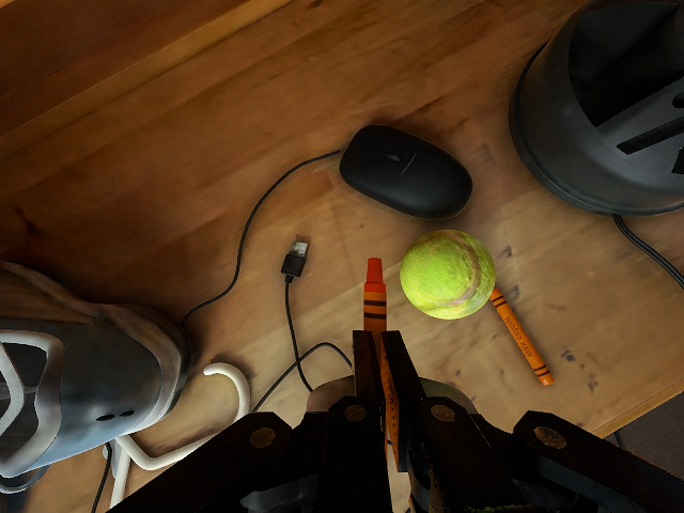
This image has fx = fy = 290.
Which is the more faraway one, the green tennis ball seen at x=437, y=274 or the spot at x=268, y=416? the green tennis ball seen at x=437, y=274
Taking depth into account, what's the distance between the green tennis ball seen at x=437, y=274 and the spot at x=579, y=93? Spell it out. two hundred one millimetres
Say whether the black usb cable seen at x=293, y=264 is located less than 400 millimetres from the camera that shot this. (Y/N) Y
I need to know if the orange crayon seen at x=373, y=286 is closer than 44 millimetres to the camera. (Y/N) N
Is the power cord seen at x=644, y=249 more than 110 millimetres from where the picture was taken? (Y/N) Y
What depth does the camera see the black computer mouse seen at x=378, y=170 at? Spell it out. two hundred twenty-seven millimetres
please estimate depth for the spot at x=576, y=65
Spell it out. two hundred twenty-eight millimetres
